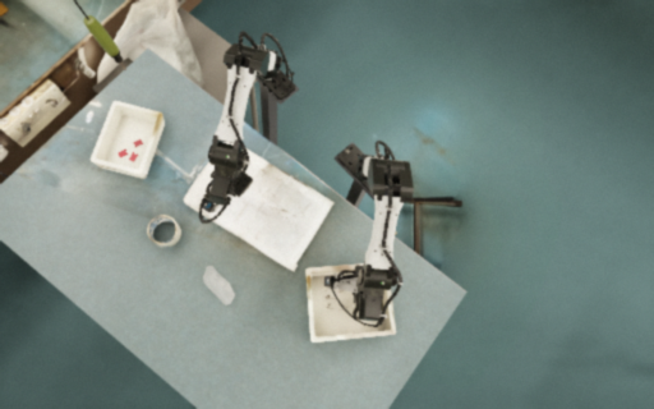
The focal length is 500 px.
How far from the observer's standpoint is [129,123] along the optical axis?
155.3 centimetres

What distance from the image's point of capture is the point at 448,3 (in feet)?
8.889

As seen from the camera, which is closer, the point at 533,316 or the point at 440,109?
the point at 533,316

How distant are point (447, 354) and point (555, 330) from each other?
0.513 meters

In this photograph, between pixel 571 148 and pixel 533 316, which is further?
pixel 571 148

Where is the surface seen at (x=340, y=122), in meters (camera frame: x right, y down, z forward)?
(0.066, -0.403, 2.452)

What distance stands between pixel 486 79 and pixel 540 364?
140.9 centimetres

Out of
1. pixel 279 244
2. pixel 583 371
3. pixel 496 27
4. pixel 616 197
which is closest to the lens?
pixel 279 244

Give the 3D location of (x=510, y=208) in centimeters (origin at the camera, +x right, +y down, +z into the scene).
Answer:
(87.8, 2.1, 240.2)

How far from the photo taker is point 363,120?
97.04 inches

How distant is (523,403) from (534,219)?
83.4 cm

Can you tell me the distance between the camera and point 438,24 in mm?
2664

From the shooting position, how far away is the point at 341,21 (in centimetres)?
261.6

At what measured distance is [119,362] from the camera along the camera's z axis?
2.056 metres

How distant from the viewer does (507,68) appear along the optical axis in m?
2.625

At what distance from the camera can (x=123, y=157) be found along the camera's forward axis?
1520 mm

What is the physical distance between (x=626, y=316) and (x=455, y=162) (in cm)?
104.7
